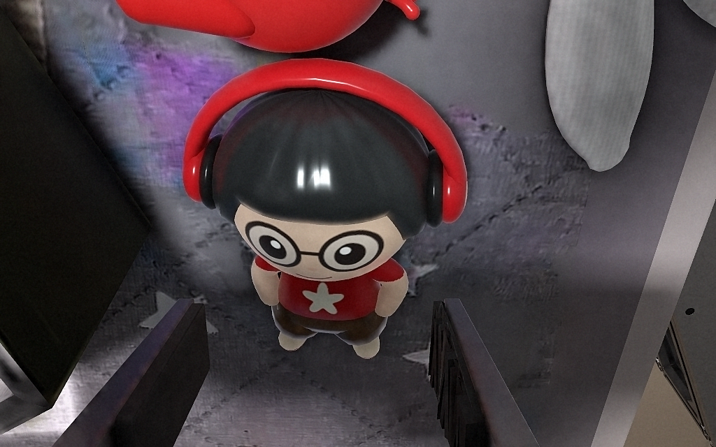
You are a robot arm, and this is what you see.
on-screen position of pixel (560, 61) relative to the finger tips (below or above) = Above.
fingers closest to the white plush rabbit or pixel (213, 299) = Pixel (213, 299).
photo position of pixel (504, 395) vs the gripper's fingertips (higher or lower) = Lower.
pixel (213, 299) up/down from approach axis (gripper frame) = 1.2 cm down.
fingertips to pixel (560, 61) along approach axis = 1.2 cm.
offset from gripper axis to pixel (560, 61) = 5.9 cm to the right, then 6.8 cm up.
